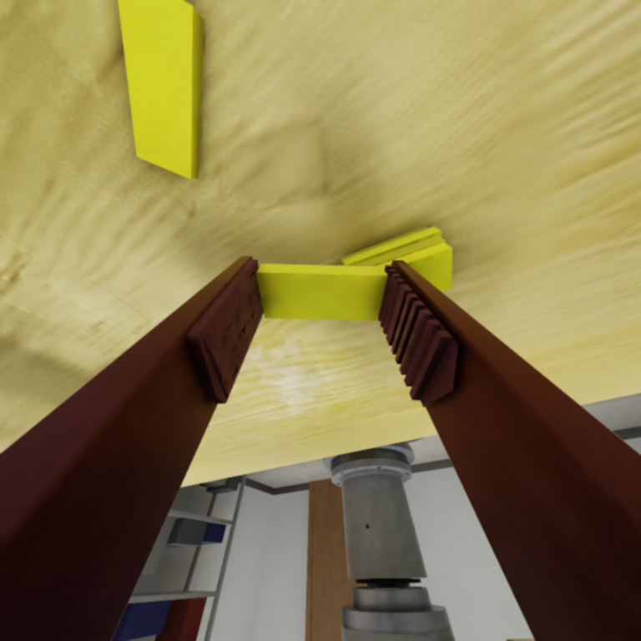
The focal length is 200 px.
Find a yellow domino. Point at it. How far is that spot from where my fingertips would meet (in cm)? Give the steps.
Where the fingertips would meet: at (322, 285), depth ≈ 7.8 cm
Yellow domino: at (332, 300), depth ≈ 7.6 cm
Forward = object depth - fingertip depth = 7.6 - 7.8 = -0.2 cm
Right of the fingertips ≈ 0.4 cm
Down from the fingertips ≈ 0.5 cm
Total distance = √(forward² + right² + down²) = √((-0.2)² + 0.4² + 0.5²) = 0.7 cm
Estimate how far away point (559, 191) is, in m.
0.095
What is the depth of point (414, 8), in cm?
6.4
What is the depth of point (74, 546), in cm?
2.0
